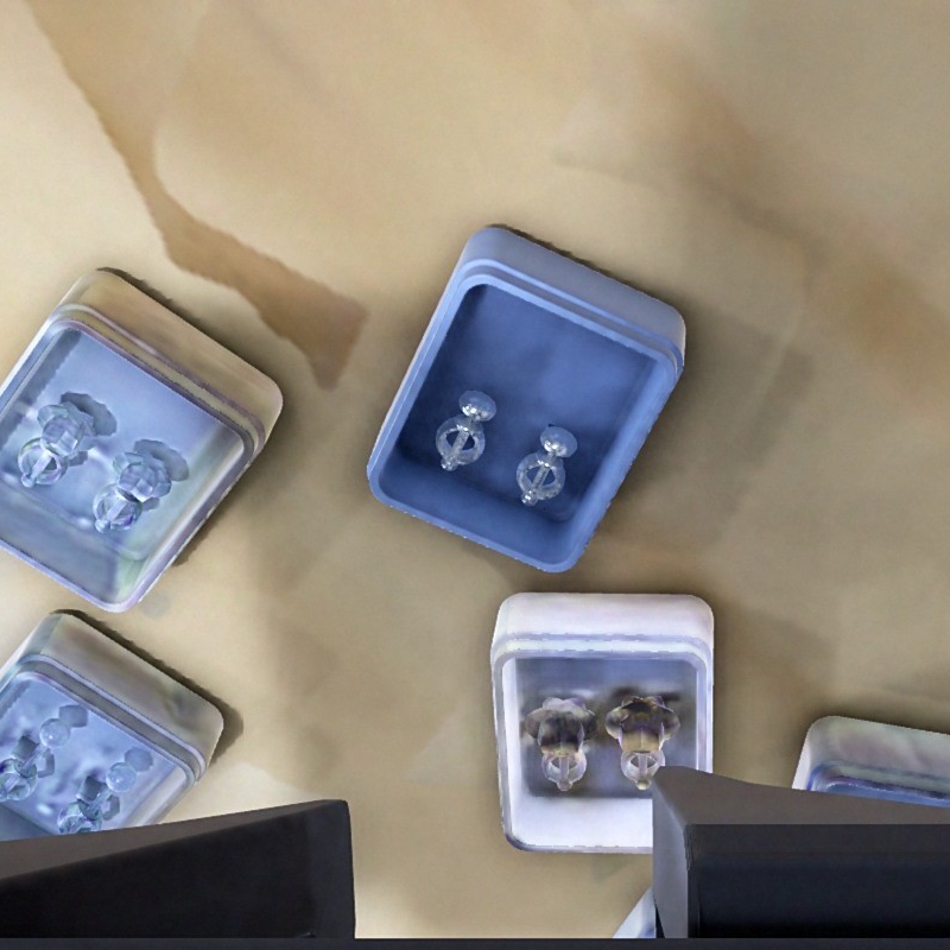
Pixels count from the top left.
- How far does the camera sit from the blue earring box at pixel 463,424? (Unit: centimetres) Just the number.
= 15.6
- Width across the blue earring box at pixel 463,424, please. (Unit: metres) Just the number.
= 0.020
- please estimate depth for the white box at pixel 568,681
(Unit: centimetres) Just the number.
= 17.5
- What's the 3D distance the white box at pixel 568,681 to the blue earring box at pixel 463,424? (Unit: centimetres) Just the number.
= 3.2
